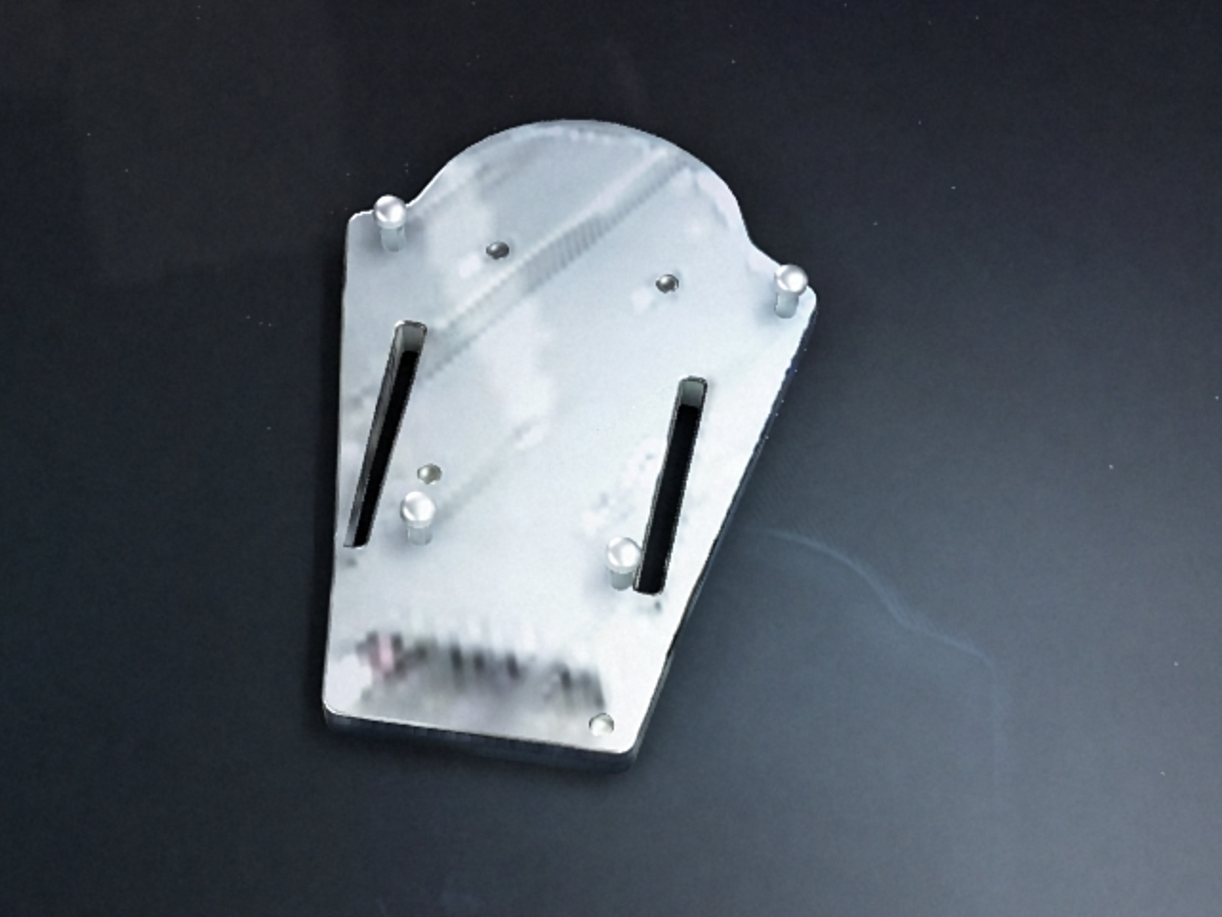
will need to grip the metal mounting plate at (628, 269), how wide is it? approx. 159 mm
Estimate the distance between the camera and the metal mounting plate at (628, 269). approx. 869 mm
